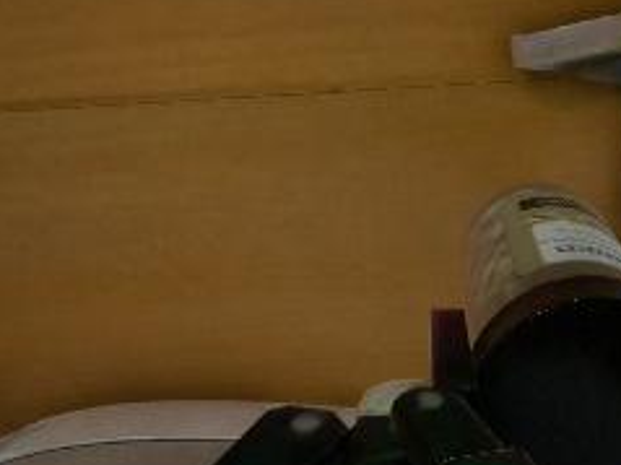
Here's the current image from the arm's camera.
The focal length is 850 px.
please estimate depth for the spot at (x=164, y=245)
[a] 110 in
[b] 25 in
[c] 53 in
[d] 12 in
d
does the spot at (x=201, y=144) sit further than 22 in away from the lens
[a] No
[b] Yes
a
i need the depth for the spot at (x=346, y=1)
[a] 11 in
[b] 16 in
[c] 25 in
a
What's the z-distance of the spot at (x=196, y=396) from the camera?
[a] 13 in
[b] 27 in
a
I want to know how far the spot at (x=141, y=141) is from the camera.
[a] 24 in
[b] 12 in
b
